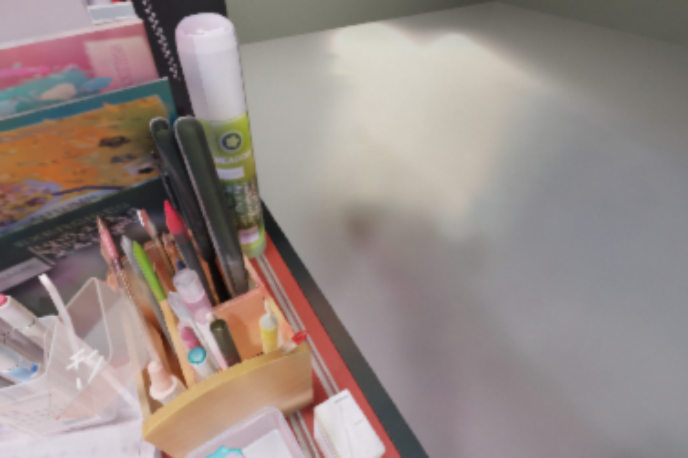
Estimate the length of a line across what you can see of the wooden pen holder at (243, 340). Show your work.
True size ≈ 22.1 cm
Opposite edges: (164, 118), (234, 424)
Size in the image = √((234 - 164)² + (424 - 118)²) = 314 px
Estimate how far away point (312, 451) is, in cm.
29.4
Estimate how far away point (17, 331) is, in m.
0.24
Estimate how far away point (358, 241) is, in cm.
154.8
